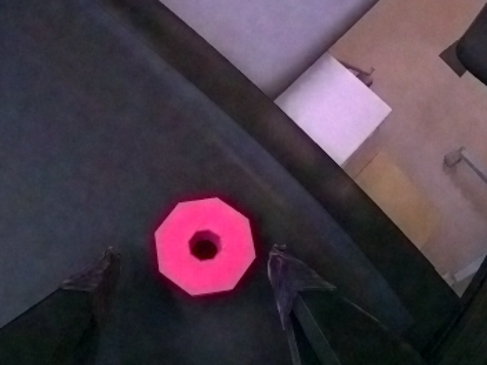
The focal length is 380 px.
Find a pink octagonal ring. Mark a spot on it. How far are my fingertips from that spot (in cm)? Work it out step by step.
Where the fingertips would meet: pixel (194, 256), depth ≈ 13.2 cm
Pink octagonal ring: pixel (199, 278), depth ≈ 12.2 cm
Forward = object depth − fingertip depth = 12.2 − 13.2 = -1.0 cm
Right of the fingertips ≈ 0.2 cm
Down from the fingertips ≈ 0.5 cm
Straight-line distance = √(forward² + right² + down²) = √((-1.0)² + 0.2² + 0.5²) = 1.1 cm
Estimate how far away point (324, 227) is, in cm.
14.6
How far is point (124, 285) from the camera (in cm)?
13.8
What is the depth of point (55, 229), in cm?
14.8
